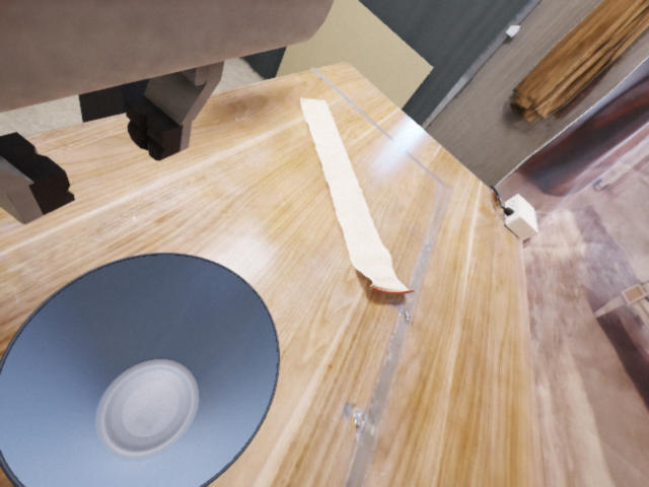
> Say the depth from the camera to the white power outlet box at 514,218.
0.762 m.
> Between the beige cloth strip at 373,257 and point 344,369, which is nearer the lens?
Point 344,369.
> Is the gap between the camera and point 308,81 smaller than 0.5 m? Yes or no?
No.
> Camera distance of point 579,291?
0.506 m.
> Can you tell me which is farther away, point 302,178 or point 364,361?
Point 302,178.
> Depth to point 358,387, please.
0.320 m.
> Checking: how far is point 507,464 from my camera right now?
0.363 m.
